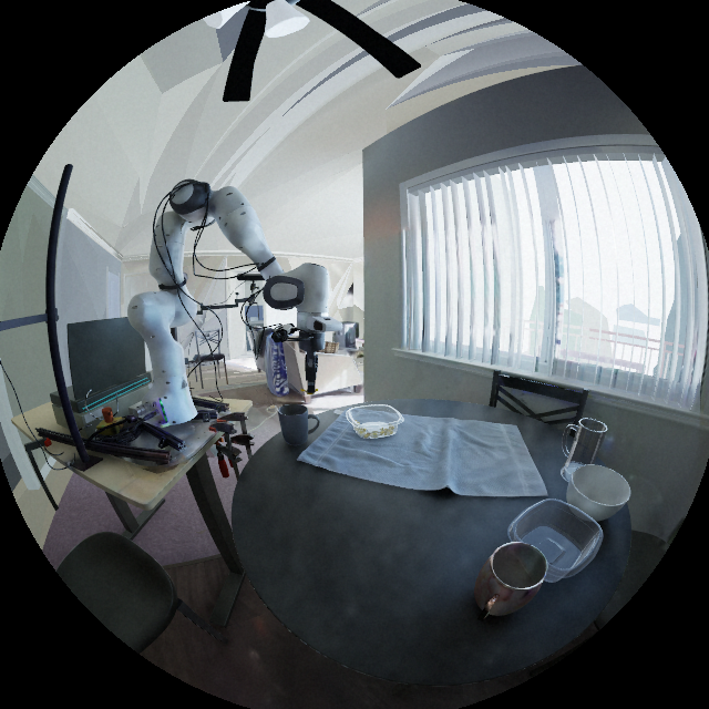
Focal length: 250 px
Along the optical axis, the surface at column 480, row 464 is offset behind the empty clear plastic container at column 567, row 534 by 30.0 cm.
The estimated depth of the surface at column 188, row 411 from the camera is 64.3 cm.
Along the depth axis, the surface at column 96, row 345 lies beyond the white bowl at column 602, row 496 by 23.5 cm.
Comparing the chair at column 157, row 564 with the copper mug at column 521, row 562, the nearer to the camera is the copper mug.
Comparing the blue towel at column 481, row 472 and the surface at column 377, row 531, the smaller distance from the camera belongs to the surface at column 377, row 531.
